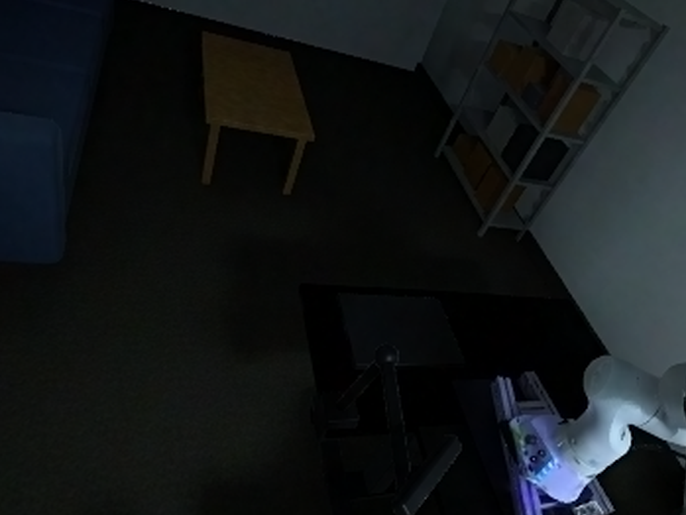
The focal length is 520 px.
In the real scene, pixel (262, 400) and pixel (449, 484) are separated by 1.02 m, point to point.
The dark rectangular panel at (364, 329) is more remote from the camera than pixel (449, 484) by 0.24 m.
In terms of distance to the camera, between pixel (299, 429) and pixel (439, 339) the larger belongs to pixel (299, 429).
